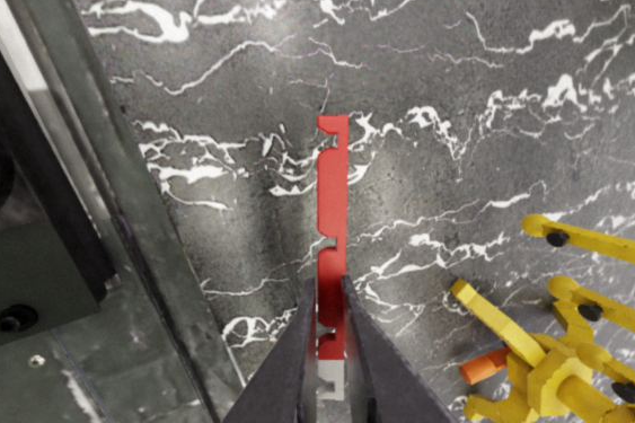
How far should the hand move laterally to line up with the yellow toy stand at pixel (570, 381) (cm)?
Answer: 20.5 to the right
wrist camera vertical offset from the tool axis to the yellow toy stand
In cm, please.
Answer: 11.0 down
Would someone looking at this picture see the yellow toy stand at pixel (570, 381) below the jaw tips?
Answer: yes
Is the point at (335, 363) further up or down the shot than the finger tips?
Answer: down
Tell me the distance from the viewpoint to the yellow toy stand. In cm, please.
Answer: 18.7
